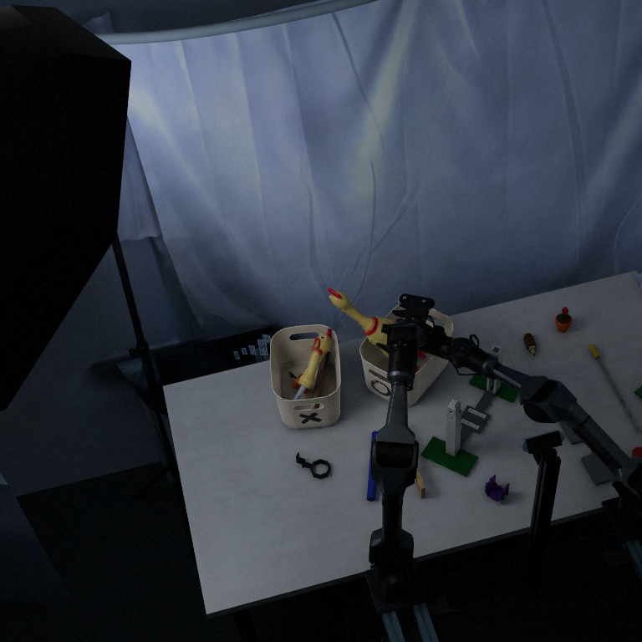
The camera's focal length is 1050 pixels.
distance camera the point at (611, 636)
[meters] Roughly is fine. 2.4 m.
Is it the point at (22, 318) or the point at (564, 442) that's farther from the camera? The point at (564, 442).
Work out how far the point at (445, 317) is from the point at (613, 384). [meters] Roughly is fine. 0.5 m.
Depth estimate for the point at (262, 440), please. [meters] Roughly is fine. 2.8 m.
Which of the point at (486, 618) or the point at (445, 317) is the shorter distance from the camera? The point at (486, 618).
